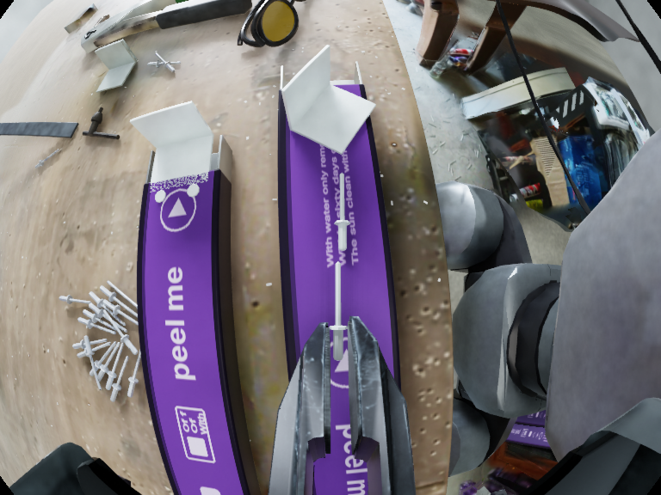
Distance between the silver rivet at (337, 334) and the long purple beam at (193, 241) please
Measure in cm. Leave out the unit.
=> 9.0
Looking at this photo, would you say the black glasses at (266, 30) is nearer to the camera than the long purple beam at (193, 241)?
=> no
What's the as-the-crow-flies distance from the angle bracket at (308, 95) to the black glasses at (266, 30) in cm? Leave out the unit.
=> 10.8
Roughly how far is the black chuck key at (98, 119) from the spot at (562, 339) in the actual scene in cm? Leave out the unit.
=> 37.7
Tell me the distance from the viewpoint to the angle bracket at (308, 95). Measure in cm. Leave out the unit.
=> 13.7
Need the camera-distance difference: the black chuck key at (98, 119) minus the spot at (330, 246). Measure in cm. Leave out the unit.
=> 3.7
